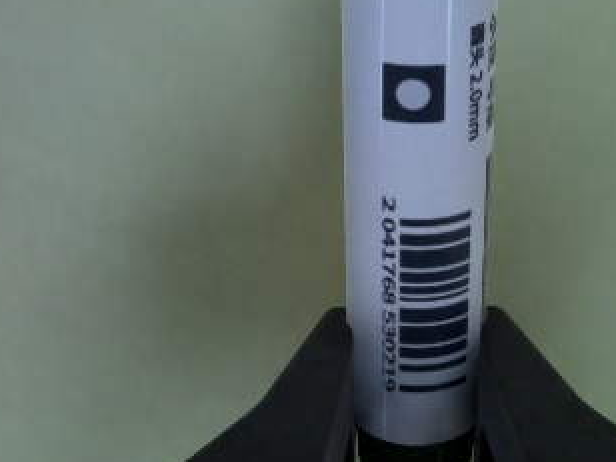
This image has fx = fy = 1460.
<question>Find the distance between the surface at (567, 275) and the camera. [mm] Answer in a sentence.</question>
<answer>From where the picture was taken, the surface at (567, 275) is about 330 millimetres away.</answer>
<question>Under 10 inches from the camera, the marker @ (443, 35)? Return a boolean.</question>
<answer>True</answer>
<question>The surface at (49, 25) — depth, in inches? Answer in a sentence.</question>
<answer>In camera coordinates, the surface at (49, 25) has a depth of 11.9 inches.</answer>
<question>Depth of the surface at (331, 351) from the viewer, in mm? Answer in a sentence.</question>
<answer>The distance between the lens and the surface at (331, 351) is 152 millimetres.</answer>
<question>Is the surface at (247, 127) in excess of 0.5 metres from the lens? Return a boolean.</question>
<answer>False</answer>
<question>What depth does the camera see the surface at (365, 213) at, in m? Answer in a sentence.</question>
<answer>Looking through the camera, the surface at (365, 213) is about 0.150 metres away.</answer>
